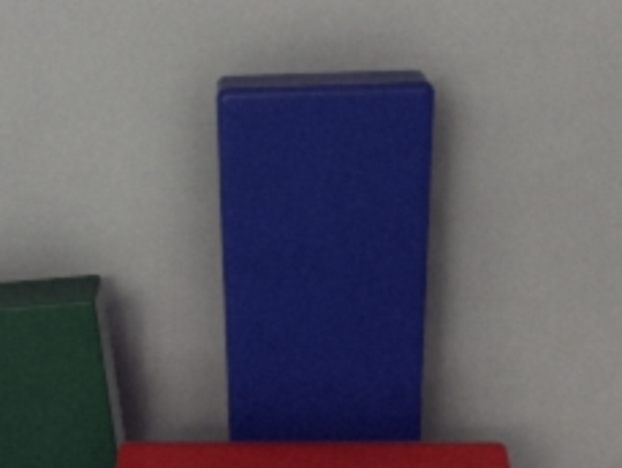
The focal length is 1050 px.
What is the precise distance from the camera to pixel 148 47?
0.106 m

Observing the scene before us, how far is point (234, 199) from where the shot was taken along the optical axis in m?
0.105

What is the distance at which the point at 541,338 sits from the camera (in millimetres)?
123

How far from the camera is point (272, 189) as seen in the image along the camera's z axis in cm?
10.5

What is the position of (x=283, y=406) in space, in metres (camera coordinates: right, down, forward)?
(-0.003, 0.019, 0.114)

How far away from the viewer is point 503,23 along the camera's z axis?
108 mm

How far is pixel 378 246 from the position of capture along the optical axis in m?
0.108

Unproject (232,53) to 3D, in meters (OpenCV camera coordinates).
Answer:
(-0.008, -0.018, 0.107)

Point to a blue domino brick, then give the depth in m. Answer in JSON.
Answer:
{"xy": [346, 278], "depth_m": 0.109}

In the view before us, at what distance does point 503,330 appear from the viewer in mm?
122

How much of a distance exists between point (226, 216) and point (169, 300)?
0.017 metres

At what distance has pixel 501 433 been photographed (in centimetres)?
12.7
